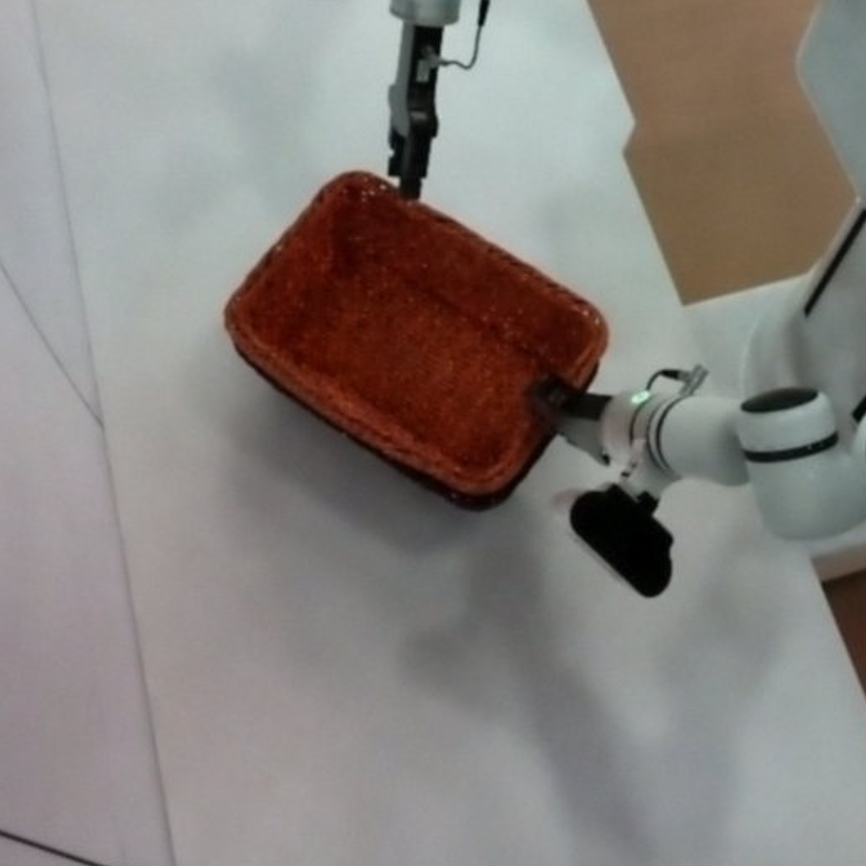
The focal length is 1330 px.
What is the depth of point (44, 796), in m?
0.726
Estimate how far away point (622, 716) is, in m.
1.137
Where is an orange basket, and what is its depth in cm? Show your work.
Location: (268, 295)
Edges: (349, 431), (476, 232)
Span in the image = sqrt((476 - 349)^2 + (431 - 232)^2) = 236 px
Physical span ≈ 21.3 cm
Depth = focal length * physical span / span in the image = 1330 * 21.3 / 236 = 120.0 cm
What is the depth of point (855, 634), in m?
1.926
